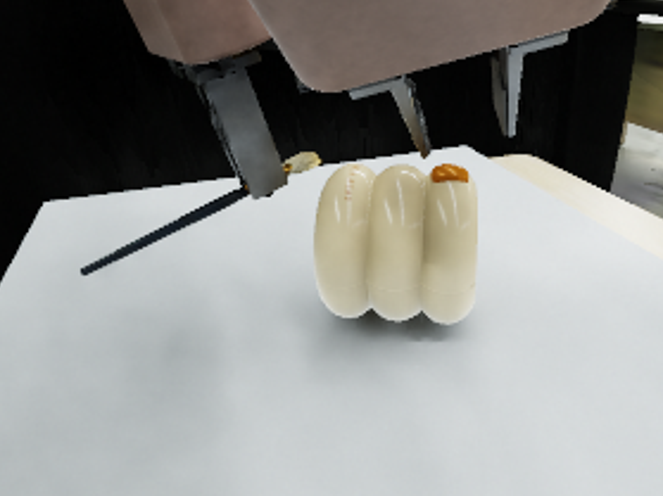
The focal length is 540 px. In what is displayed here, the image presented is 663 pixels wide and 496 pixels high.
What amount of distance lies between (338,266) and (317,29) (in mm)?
156

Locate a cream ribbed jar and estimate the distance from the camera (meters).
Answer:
(409,248), 0.313 meters

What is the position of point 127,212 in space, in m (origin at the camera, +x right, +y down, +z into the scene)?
(-0.197, -0.042, 0.565)

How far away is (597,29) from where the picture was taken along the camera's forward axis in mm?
1331

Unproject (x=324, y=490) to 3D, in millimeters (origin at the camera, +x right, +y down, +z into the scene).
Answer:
(1, 109, 267)

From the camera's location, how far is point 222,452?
0.957 feet

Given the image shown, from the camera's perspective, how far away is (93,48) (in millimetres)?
1459

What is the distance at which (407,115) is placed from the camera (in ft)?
0.913

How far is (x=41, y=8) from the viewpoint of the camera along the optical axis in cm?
140.8

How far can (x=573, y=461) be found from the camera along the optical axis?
264mm

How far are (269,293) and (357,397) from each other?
12.8 centimetres

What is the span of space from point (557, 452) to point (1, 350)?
341mm

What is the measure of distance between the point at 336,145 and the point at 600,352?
1.355m

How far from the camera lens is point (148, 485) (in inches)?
11.00

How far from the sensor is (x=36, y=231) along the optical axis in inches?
21.15
